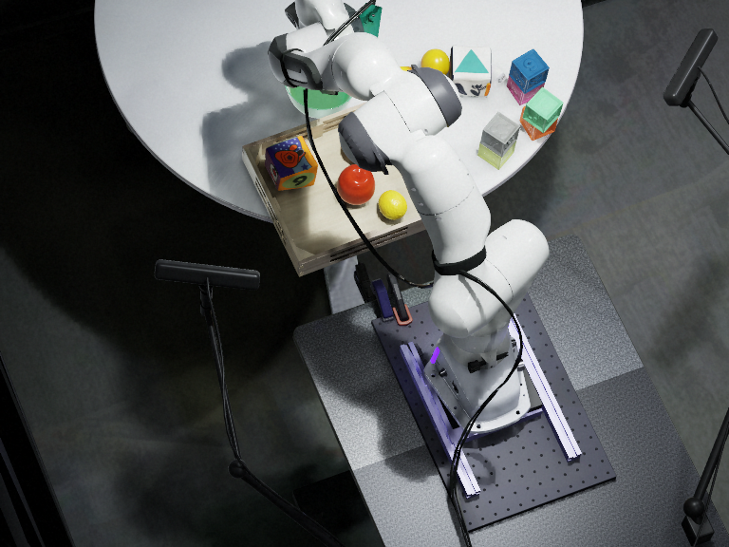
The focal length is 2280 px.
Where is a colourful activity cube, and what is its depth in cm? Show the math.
Pixel: (293, 167)
Edge pixels: (280, 142), (302, 187)
Span in the image = √((302 − 280)² + (187 − 142)²) = 50 px
Real span ≈ 10.2 cm
Depth = focal length × real span / span in the image = 2280 × 10.2 / 50 = 465.1 cm
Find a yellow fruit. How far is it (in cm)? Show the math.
Pixel: (389, 209)
Edge pixels: (386, 191), (399, 218)
Span in the image = √((399 − 386)² + (218 − 191)²) = 30 px
Real span ≈ 5.8 cm
Depth = focal length × real span / span in the image = 2280 × 5.8 / 30 = 440.8 cm
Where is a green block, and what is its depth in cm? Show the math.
Pixel: (541, 120)
Edge pixels: (529, 123), (556, 96)
Span in the image = √((556 − 529)² + (123 − 96)²) = 38 px
Real span ≈ 7.7 cm
Depth = focal length × real span / span in the image = 2280 × 7.7 / 38 = 462.0 cm
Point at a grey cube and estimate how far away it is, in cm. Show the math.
Pixel: (507, 134)
Edge pixels: (489, 149), (509, 119)
Span in the image = √((509 − 489)² + (149 − 119)²) = 36 px
Real span ≈ 7.3 cm
Depth = focal length × real span / span in the image = 2280 × 7.3 / 36 = 462.3 cm
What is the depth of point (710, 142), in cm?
547.1
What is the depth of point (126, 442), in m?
5.02
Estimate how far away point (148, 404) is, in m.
5.07
